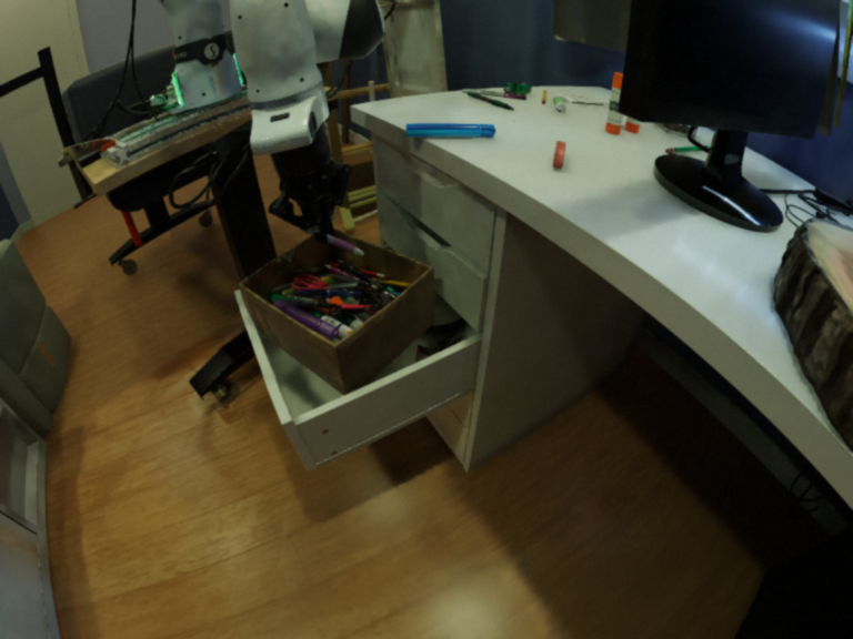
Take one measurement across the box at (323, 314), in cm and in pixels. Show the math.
Physical size ≈ 23.1 cm
Edge pixels: (284, 351), (393, 251)
Size in the image = √((393 - 284)² + (351 - 251)²) = 148 px
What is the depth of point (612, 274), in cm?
30.8
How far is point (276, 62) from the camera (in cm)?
31.8
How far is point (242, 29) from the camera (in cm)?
28.6
